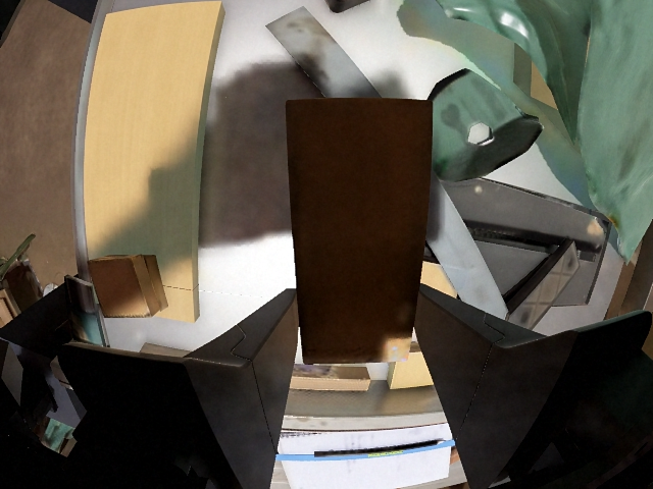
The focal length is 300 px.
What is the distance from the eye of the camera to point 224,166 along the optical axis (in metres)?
0.205

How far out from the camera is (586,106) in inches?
5.00

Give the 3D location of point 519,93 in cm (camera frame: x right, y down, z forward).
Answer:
(17.1, -13.4, 20.6)

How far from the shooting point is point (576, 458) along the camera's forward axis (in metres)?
0.029

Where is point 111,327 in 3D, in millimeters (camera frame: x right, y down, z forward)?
(-206, 80, 233)

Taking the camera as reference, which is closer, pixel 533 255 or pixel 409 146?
pixel 409 146

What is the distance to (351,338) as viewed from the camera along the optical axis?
0.103m

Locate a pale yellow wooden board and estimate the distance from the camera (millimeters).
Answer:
(131,75), 162 millimeters

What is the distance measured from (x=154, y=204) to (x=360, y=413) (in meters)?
0.231

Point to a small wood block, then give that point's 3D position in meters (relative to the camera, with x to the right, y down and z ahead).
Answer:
(115, 291), at (-0.148, 0.033, 0.176)

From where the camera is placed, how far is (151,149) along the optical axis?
180 mm

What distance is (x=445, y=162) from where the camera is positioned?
0.215 m

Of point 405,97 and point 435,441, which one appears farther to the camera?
point 435,441

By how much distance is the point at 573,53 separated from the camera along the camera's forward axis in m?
0.131

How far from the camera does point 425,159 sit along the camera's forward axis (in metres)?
0.083

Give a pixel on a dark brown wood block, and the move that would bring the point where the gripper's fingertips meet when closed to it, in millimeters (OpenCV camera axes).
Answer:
(349, 257), offset (-1, -16, -16)

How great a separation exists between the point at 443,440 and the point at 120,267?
0.371 meters

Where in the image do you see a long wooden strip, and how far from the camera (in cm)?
(342, 375), 25.1 cm

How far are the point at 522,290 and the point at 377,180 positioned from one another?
24.5cm

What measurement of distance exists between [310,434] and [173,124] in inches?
12.55
